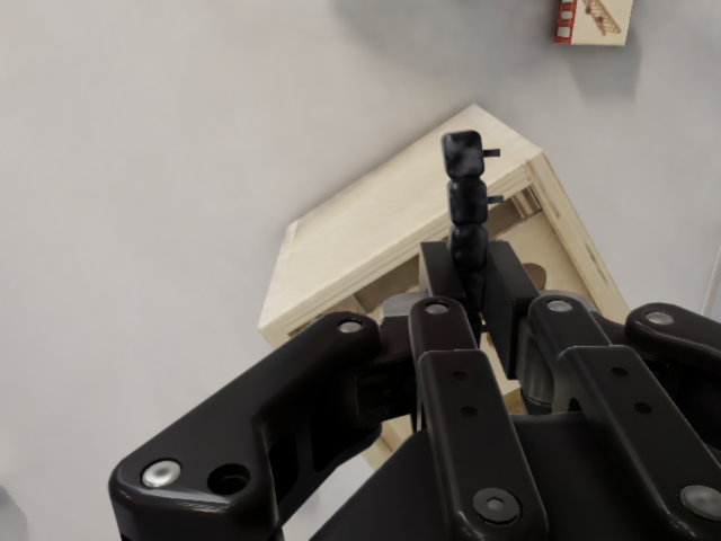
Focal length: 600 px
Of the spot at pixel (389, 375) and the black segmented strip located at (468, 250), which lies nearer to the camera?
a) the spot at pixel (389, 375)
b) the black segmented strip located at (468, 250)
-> a) the spot at pixel (389, 375)
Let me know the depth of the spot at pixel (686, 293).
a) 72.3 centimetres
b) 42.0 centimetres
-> b) 42.0 centimetres
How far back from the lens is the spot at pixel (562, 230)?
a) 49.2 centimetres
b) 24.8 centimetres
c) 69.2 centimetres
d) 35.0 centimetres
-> b) 24.8 centimetres
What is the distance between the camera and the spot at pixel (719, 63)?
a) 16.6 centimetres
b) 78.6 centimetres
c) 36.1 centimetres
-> c) 36.1 centimetres
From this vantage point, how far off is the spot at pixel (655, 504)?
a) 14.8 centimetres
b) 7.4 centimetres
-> b) 7.4 centimetres
